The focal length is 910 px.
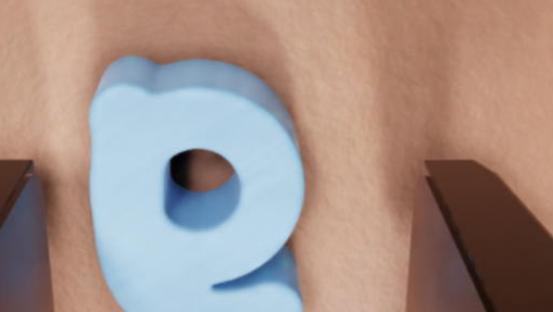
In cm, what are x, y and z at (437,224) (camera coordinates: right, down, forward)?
(1.5, 0.6, 8.4)

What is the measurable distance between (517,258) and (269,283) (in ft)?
0.110

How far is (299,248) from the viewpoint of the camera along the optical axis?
0.364ft

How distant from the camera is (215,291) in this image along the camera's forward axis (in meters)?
0.100

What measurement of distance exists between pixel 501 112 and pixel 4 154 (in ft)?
0.189

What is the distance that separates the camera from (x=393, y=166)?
0.353 feet

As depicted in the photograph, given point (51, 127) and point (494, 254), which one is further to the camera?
point (51, 127)

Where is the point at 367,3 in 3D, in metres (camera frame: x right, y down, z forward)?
(0.010, -0.017, 0.100)

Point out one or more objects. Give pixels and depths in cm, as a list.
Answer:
- blue letter (215, 257): 9.9 cm

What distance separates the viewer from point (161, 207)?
9.6cm

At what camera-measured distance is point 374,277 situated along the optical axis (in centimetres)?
11.3

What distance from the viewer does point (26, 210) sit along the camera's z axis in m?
0.088

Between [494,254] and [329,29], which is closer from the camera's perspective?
[494,254]

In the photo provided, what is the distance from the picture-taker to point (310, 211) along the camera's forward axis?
0.358 ft

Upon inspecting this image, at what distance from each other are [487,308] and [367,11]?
0.141 ft

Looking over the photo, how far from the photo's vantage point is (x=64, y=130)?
0.104 meters

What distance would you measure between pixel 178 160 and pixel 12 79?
21 mm
